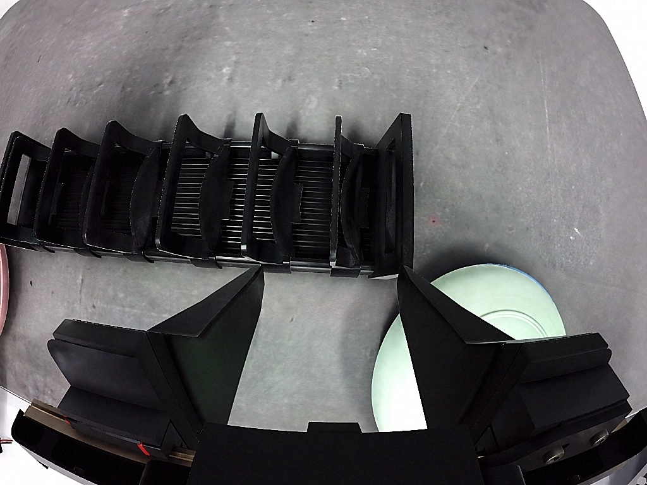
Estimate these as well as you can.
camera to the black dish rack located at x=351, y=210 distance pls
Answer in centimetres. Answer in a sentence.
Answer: The distance between the lens and the black dish rack located at x=351, y=210 is 26.1 cm.
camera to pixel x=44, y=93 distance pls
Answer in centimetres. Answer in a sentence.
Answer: The distance between the lens and pixel x=44, y=93 is 29.9 cm.
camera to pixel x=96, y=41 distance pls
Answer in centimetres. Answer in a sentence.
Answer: The distance between the lens and pixel x=96, y=41 is 31.3 cm.
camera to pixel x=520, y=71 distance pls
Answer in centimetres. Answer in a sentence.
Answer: The distance between the lens and pixel x=520, y=71 is 32.0 cm.
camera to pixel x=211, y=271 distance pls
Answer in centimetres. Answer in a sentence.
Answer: The distance between the lens and pixel x=211, y=271 is 27.1 cm.
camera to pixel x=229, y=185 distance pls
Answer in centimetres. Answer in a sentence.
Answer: The distance between the lens and pixel x=229, y=185 is 26.9 cm.
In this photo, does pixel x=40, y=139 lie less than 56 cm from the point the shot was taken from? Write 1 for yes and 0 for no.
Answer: 1
